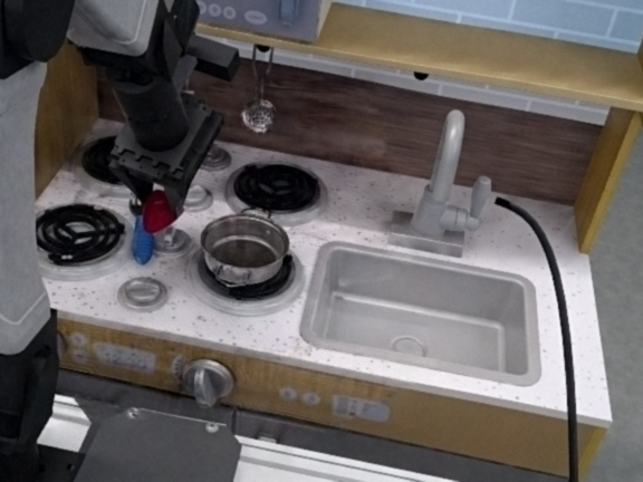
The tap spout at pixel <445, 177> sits 91 cm from the camera.
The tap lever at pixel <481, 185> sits 100 cm from the camera.
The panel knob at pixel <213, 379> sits 91 cm from the camera.
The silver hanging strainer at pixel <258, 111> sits 109 cm from the camera.
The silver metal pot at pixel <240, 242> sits 99 cm from the camera.
